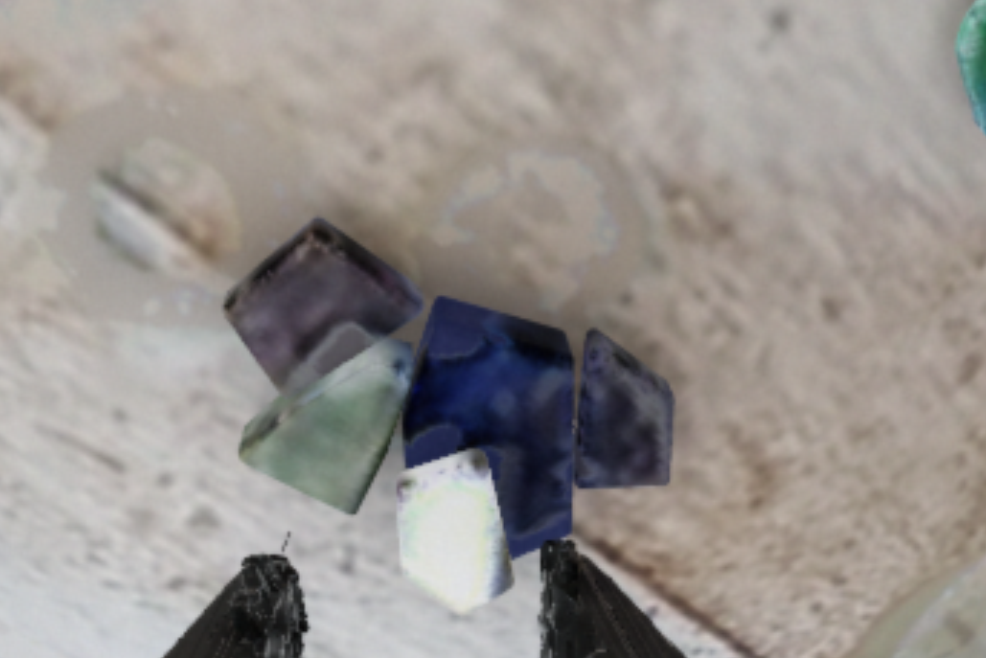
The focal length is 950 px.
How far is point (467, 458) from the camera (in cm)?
10.3
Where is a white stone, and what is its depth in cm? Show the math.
Position in the image: (438, 541)
Endpoints: (400, 548), (502, 523)
Apparent size = √((502 − 400)² + (548 − 523)²) = 105 px
Real size ≈ 1.2 cm
Depth = focal length × real size ÷ apparent size = 950 × 1.2 ÷ 105 = 10.9 cm
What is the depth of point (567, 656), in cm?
8.0
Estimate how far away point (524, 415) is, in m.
0.103
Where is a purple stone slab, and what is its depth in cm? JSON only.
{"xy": [645, 409], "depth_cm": 10.5}
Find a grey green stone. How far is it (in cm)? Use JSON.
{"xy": [314, 423], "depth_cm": 10.5}
